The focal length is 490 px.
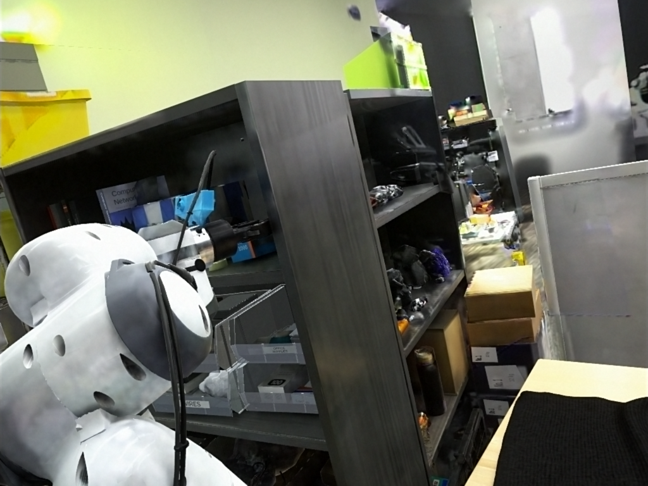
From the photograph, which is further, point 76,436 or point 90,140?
point 90,140

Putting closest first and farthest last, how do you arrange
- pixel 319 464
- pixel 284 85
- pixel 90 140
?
pixel 284 85 → pixel 90 140 → pixel 319 464

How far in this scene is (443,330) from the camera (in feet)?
5.640

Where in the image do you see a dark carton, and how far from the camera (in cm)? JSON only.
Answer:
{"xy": [508, 373], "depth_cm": 180.0}

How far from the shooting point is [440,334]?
5.675ft

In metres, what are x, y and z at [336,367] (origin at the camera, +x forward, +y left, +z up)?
(1.051, -0.028, -0.267)

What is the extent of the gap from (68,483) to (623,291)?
2270 millimetres

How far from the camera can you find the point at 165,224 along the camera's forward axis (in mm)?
773

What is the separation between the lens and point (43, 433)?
0.364m

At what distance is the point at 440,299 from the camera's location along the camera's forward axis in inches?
65.50

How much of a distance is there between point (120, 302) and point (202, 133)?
1149 mm

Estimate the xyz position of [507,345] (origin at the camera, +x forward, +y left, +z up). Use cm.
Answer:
(177.7, -66.6, -37.2)

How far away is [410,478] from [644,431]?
581 millimetres

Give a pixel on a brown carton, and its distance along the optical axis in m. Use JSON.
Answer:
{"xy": [497, 287], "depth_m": 1.810}

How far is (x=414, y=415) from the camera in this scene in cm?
136.7

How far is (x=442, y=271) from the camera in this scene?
1.849 meters

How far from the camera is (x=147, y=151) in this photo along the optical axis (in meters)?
1.577

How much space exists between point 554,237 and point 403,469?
133.7cm

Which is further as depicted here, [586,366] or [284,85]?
[586,366]
